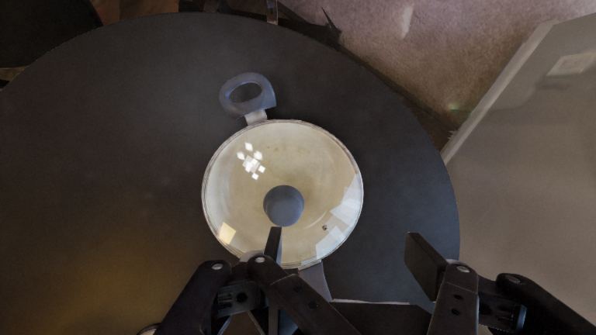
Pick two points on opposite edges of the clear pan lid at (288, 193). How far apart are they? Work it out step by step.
Real size ≈ 26.4 cm
Edges: (204, 173), (360, 211)
Size in pixels = √((360 − 204)² + (211 − 173)²) = 161 px
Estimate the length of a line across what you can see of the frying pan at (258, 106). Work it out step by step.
Real size ≈ 7.9 cm
Edges: (222, 107), (273, 90)
Size in pixels = √((273 − 222)² + (107 − 90)²) = 54 px
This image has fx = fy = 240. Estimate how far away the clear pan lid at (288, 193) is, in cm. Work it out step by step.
Distance = focal length × real size ÷ size in pixels = 240 × 26.4 ÷ 161 = 39.4 cm
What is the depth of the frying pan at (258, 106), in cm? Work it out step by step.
Distance = focal length × real size ÷ size in pixels = 240 × 7.9 ÷ 54 = 35.1 cm
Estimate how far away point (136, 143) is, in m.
0.44
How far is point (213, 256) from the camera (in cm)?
50.6
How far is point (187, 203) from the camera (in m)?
0.47
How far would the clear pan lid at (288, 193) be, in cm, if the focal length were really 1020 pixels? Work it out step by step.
Distance = focal length × real size ÷ size in pixels = 1020 × 26.4 ÷ 161 = 167.3 cm
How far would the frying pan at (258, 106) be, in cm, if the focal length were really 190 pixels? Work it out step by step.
Distance = focal length × real size ÷ size in pixels = 190 × 7.9 ÷ 54 = 27.8 cm
